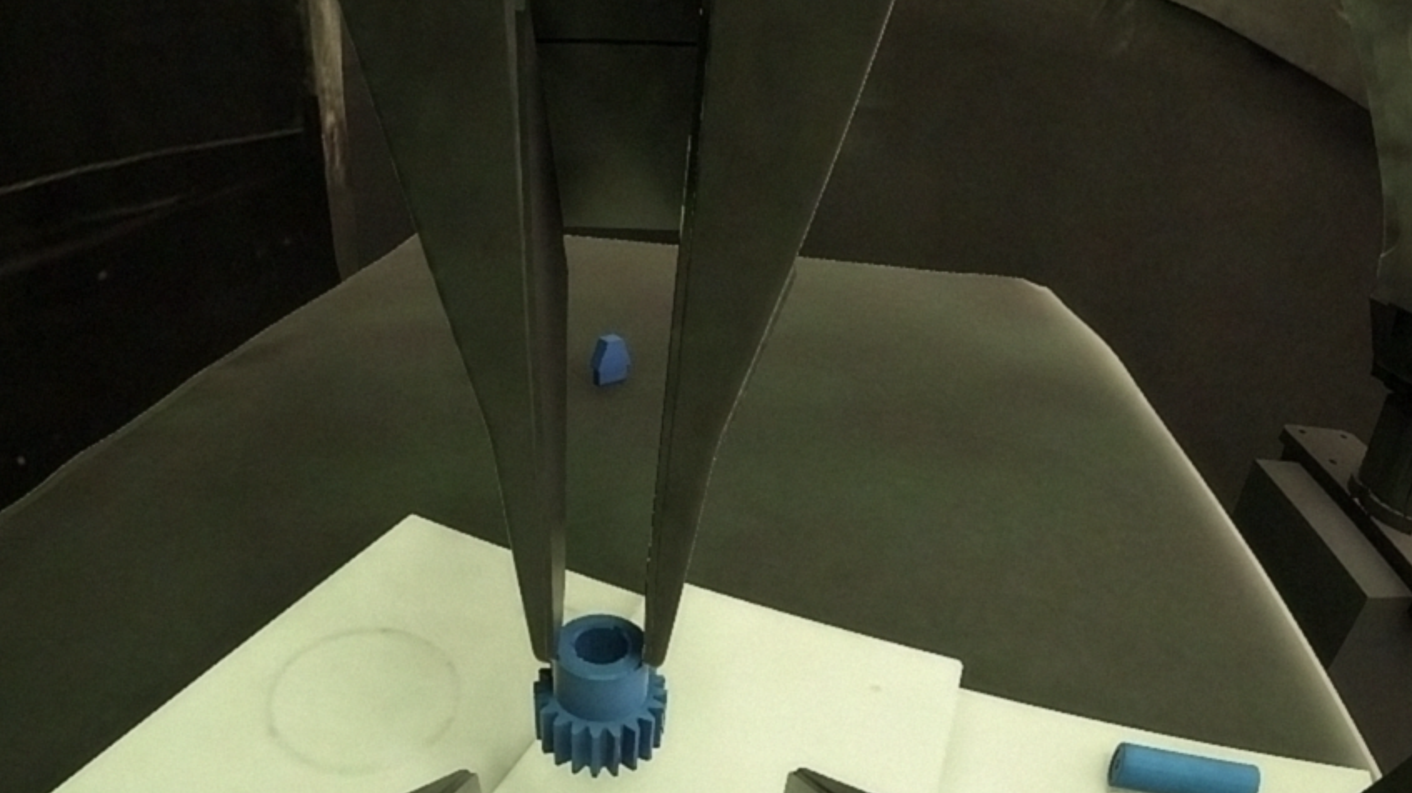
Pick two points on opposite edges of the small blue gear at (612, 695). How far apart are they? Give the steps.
True size ≈ 2.1 cm
Edges: (533, 695), (666, 695)
Size in pixels = 666 − 533 = 133 px
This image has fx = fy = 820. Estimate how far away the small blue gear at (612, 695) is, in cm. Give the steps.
Depth = focal length × true size ÷ size in pixels = 820 × 2.1 ÷ 133 = 12.9 cm
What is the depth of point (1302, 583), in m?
0.325
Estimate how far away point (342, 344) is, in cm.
50.5
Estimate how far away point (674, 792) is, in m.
0.191
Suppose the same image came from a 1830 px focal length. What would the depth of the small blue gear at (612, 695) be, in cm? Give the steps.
Depth = focal length × true size ÷ size in pixels = 1830 × 2.1 ÷ 133 = 28.9 cm
